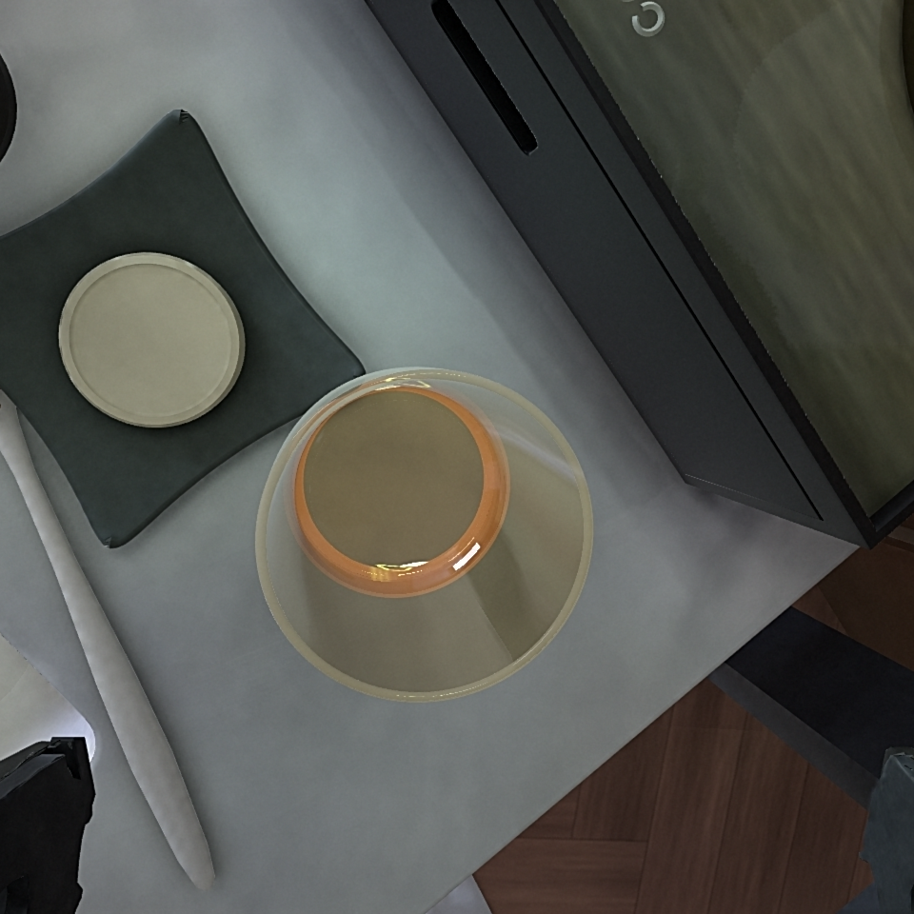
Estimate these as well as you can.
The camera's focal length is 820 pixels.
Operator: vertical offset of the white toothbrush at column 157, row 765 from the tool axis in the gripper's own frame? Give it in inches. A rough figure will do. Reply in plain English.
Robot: The up/down move of the end effector in its own frame that lines it up with the white toothbrush at column 157, row 765 is 4 inches down.
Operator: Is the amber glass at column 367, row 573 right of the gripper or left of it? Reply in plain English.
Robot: To bring the tool in line with the amber glass at column 367, row 573, nudge it left.
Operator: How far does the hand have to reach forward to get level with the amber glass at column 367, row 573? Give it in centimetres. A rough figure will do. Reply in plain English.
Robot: Along the tool axis, the amber glass at column 367, row 573 sits beyond the tool tip by 13 centimetres.
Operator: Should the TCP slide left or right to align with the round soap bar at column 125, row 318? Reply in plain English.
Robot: To line up with the round soap bar at column 125, row 318, the gripper must shift left.
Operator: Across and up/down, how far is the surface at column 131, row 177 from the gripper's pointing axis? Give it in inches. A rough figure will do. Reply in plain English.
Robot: The sideways and vertical offset from the gripper's axis to the surface at column 131, row 177 is 4 inches to the left and 2 inches up.
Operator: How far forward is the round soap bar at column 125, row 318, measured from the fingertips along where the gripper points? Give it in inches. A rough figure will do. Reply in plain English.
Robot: Along the tool axis, the round soap bar at column 125, row 318 sits beyond the tool tip by 5 inches.
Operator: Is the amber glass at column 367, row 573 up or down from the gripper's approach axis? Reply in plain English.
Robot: For pointing at the amber glass at column 367, row 573, the required vertical shift in the gripper's own frame is down.
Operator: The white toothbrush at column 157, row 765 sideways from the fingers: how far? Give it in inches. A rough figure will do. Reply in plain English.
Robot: Compared with the fingertips, the white toothbrush at column 157, row 765 sits off to the side by 4 inches to the left.
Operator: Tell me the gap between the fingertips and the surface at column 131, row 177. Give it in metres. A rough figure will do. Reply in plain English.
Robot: The distance separating the surface at column 131, row 177 from the fingertips is 0.19 metres.
